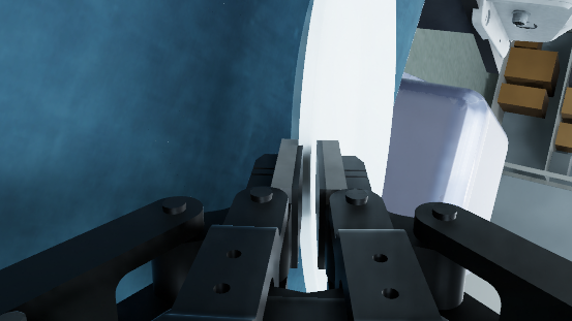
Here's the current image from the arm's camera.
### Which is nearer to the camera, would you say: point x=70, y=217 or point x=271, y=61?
point x=70, y=217

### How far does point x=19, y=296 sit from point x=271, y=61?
17.9 cm

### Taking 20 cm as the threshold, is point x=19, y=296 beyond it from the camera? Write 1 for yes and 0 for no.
0

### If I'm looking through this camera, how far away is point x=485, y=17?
49.1 cm

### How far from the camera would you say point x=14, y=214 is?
15.9 cm

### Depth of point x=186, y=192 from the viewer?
21.9 cm

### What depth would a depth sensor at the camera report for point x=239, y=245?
8.8 cm

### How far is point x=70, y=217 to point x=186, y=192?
5.4 cm

